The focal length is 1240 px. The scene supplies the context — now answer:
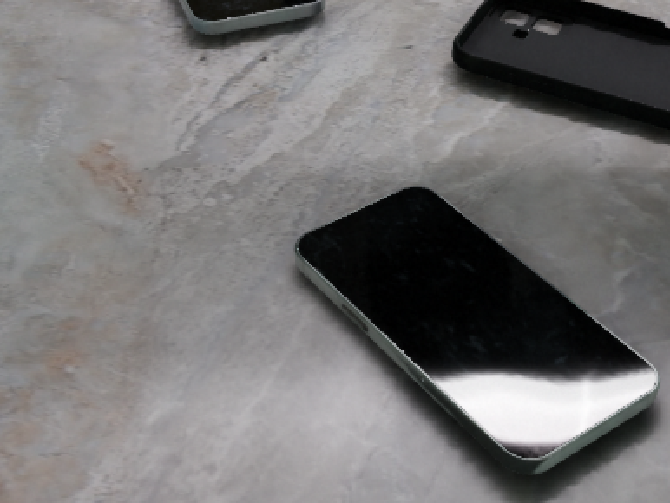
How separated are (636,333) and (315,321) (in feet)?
0.41

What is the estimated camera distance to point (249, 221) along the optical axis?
0.53m

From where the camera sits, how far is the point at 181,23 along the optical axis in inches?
25.41

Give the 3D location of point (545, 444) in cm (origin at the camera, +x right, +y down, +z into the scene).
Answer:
(7.2, 6.6, 42.4)

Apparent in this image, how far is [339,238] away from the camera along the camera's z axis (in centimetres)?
50.8

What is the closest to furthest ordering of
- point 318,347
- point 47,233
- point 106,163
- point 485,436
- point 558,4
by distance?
point 485,436
point 318,347
point 47,233
point 106,163
point 558,4

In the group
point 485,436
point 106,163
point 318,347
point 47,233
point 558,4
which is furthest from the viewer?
point 558,4

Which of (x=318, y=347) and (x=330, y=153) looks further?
(x=330, y=153)

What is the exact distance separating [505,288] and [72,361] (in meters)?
0.17

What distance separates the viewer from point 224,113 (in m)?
0.59

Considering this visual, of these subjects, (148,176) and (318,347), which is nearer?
(318,347)

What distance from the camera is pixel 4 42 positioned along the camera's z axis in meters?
0.63

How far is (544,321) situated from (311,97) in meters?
0.18

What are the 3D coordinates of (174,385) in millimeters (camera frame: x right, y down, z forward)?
(-60, 50, 462)

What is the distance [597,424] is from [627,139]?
7.14 inches

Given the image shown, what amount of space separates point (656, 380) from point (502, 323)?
0.06m

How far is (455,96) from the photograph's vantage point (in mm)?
595

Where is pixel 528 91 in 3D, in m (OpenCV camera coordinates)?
(0.093, -0.077, 0.597)

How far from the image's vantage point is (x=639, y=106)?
1.866 ft

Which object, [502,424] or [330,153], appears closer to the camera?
[502,424]

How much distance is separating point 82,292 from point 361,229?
0.380 ft

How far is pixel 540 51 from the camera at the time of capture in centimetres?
61.5

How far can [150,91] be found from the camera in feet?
1.97
